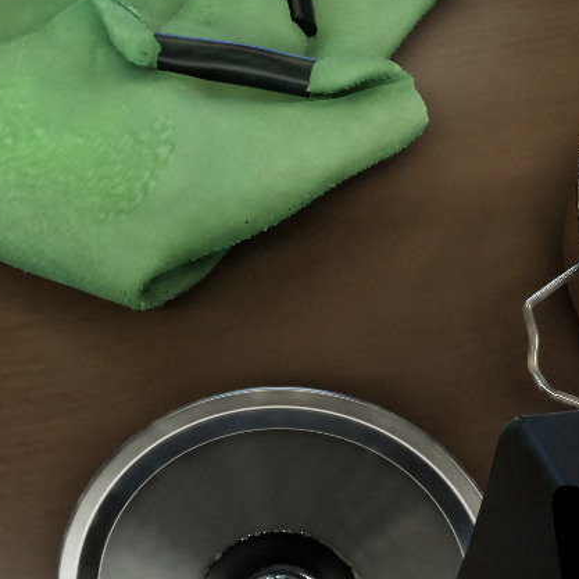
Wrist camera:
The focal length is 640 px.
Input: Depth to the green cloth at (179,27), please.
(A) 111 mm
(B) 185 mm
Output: B
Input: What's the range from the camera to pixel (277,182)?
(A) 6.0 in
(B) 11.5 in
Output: A
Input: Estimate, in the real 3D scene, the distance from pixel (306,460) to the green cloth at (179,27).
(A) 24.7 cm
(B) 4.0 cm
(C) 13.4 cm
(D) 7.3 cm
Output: C
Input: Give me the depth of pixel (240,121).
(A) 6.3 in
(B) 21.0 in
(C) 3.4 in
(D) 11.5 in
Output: A
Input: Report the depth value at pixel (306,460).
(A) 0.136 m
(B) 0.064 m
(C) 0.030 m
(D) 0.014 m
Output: A
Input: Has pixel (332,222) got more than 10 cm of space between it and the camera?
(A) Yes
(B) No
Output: A
